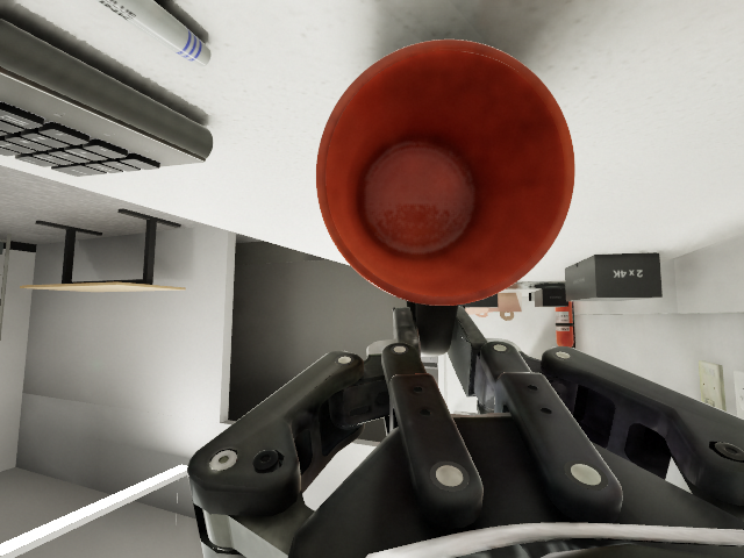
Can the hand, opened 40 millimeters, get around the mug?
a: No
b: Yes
a: No
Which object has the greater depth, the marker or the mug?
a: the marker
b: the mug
b: the mug
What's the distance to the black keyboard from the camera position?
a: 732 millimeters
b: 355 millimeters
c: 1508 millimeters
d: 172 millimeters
d: 172 millimeters
